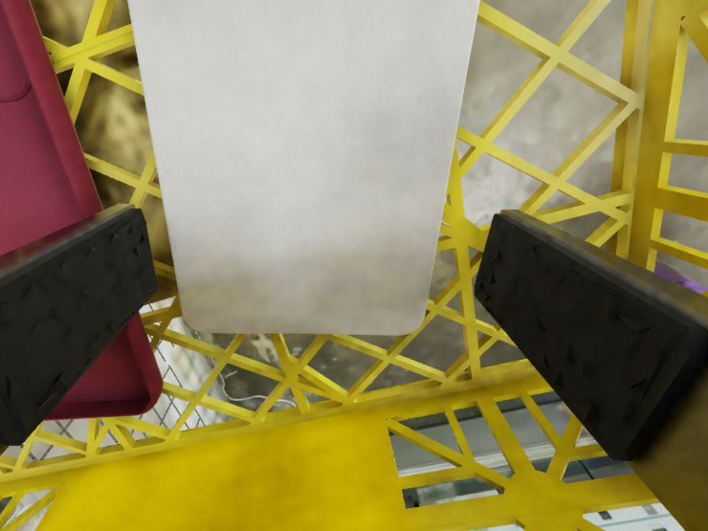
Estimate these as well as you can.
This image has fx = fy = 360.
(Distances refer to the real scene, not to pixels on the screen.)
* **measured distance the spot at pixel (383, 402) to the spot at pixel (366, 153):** 8.7 centimetres
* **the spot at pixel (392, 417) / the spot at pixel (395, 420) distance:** 0.2 centimetres
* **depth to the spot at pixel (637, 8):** 9.6 centimetres
